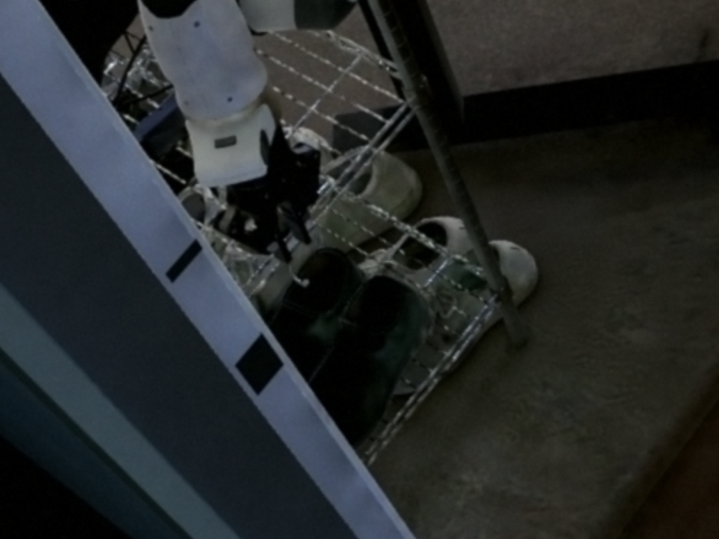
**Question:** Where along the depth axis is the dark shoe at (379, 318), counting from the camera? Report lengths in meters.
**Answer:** 1.98

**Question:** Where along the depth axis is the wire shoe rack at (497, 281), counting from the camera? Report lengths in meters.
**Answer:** 1.97

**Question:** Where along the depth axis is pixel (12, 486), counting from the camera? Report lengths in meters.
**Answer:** 2.29

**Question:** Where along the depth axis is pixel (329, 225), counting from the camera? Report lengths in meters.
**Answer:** 2.23

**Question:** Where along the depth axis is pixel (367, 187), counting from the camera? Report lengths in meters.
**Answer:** 2.24

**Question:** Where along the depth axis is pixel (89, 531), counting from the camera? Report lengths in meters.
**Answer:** 2.21

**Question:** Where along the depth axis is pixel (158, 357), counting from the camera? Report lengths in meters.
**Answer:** 0.96

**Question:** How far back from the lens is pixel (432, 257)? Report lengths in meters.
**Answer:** 2.20

